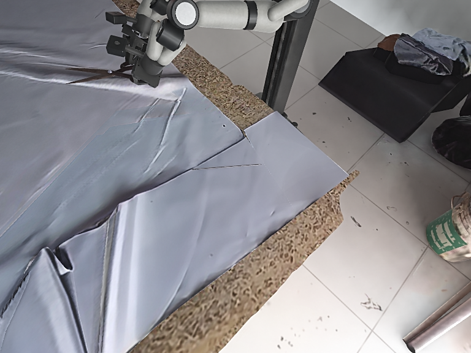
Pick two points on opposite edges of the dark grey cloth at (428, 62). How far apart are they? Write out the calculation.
Real size ~ 37.1 cm
Endpoints: (395, 44), (448, 74)
Size in pixels = sqrt((448 - 395)**2 + (74 - 44)**2) = 61 px
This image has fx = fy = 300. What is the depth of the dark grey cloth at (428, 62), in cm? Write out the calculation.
Distance from the camera = focal length * real size / size in pixels = 300 * 37.1 / 61 = 182.5 cm
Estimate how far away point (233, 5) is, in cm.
68.2
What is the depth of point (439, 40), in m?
1.850
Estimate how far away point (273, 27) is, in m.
0.735
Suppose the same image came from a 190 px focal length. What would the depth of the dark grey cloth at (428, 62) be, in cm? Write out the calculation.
Distance from the camera = focal length * real size / size in pixels = 190 * 37.1 / 61 = 115.6 cm
